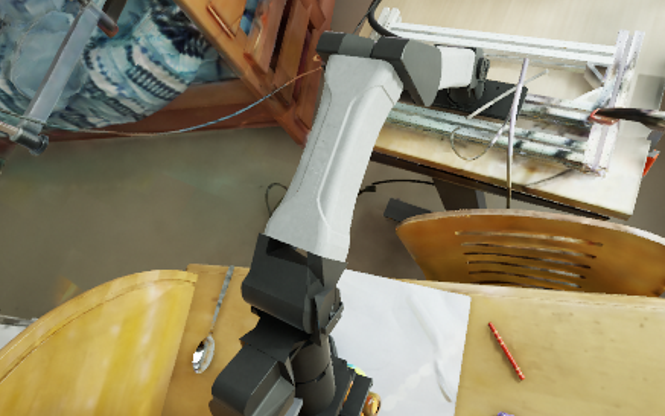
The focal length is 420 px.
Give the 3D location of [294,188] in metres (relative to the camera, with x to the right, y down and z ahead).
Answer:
(-0.034, -0.020, 0.375)

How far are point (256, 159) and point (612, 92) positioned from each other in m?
1.503

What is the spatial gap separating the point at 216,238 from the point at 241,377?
5.160 feet

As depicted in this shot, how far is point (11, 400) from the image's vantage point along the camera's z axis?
22.43 inches

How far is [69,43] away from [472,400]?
2.563ft

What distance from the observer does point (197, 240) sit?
1.904m

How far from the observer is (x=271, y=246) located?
380mm

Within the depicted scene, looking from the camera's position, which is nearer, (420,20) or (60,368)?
(60,368)

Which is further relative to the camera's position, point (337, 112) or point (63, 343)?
point (63, 343)

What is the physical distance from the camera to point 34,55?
5.581ft

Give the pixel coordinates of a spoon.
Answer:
(198,368)

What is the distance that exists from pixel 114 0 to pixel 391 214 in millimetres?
1074

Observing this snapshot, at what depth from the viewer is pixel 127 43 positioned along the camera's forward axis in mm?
1518

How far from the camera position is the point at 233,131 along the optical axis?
2.059 m

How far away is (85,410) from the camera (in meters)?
0.670

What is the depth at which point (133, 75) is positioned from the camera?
1.530 m

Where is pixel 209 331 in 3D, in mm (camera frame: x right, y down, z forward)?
(-235, 228, 839)
